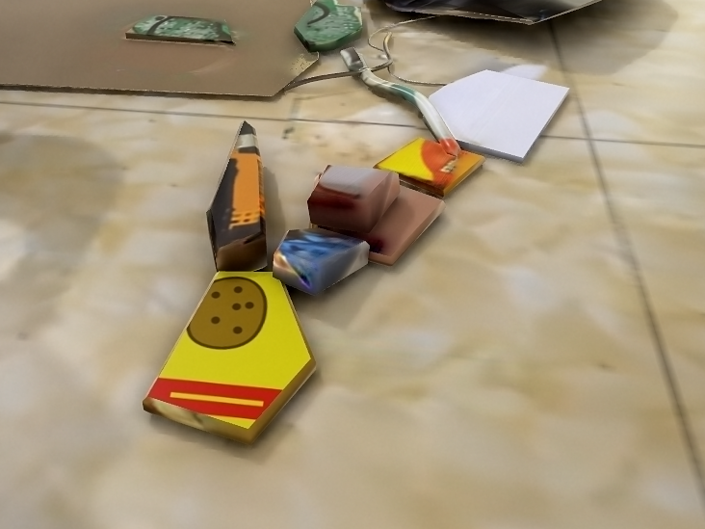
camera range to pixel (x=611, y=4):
79 cm
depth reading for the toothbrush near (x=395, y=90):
61 cm
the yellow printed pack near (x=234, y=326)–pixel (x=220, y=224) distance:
7 cm
